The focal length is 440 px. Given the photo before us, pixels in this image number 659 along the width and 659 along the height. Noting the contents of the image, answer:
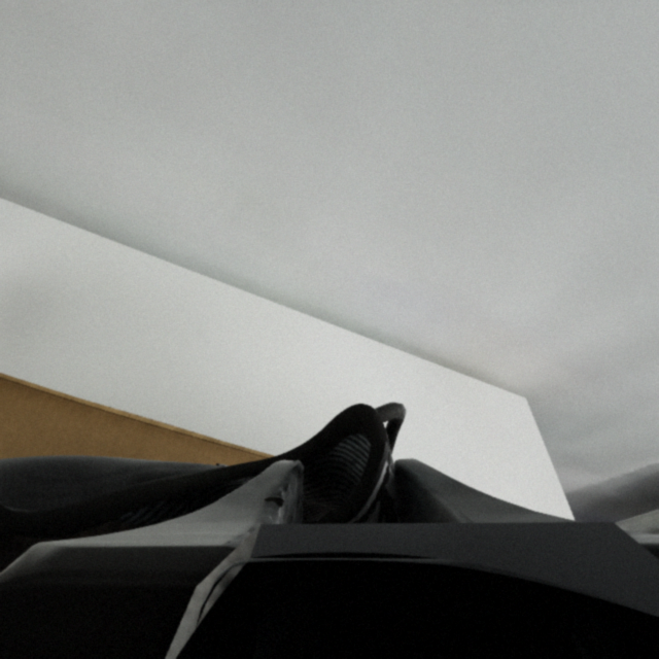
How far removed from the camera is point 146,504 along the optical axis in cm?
9.5

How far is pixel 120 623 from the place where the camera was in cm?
3.4

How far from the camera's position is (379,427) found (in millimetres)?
90

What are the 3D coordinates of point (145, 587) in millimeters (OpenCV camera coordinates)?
(-14, 20, 34)

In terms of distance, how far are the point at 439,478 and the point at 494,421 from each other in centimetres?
55.5

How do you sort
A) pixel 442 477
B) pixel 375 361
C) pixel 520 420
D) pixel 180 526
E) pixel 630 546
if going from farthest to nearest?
pixel 520 420
pixel 375 361
pixel 442 477
pixel 180 526
pixel 630 546

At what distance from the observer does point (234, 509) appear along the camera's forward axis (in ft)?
0.213

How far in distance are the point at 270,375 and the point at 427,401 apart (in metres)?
0.214

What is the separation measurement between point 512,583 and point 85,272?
43.7cm

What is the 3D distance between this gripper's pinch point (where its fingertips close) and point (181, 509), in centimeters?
6.3

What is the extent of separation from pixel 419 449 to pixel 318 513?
33.0cm

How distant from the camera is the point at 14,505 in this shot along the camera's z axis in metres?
0.081

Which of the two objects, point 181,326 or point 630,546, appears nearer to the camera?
point 630,546

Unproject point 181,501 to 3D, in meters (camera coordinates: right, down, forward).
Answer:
(-0.046, 0.054, 0.138)

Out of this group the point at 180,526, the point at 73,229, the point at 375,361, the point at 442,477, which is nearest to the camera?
the point at 180,526

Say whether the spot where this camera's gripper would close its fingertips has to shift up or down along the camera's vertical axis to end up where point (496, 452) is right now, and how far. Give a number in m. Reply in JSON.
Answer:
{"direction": "down", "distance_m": 0.115}

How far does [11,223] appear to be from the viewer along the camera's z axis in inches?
14.84

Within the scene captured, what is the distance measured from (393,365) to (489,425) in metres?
0.159

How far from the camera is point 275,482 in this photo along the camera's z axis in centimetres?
8.0

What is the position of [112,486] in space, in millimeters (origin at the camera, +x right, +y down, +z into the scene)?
(-48, 35, 97)

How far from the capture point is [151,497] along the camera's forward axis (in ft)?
0.314

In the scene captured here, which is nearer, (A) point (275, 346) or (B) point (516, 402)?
(A) point (275, 346)

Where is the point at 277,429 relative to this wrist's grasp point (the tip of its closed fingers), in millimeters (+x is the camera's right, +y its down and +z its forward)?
(-51, 51, 293)

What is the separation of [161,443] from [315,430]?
0.743ft

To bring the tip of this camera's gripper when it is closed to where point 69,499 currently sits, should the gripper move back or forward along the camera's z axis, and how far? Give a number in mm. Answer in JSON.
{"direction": "back", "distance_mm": 17}

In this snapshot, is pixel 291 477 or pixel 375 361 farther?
pixel 375 361

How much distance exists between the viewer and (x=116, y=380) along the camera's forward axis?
34.6cm
